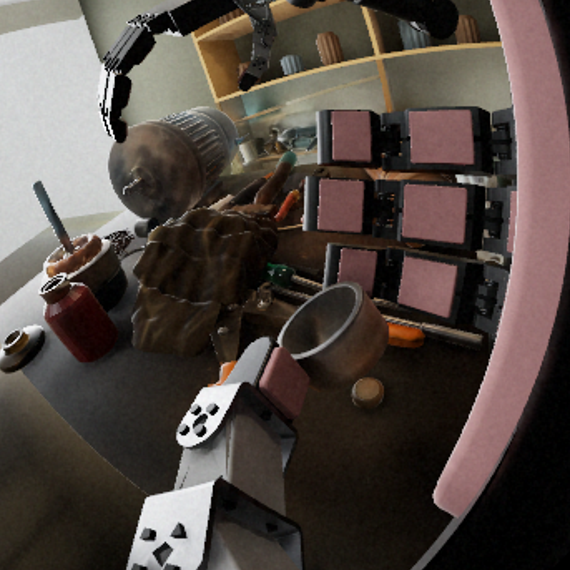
Question: depth of the red bottle located at [77, 326] relative to the metal sleeve located at [336, 353], how much more
Answer in mm.
Answer: 140

Question: Determine whether the electric motor located at [143, 171] is positioned farther from the camera than the brown cloth rag located at [196, 281].
Answer: Yes

Question: Could you estimate how much farther the point at [366, 117] is from the camera than the point at [275, 474] (mm)?
Answer: 37

Question: Distance, the metal sleeve located at [336, 353] to the electric motor located at [143, 171] (mm)?
Answer: 473

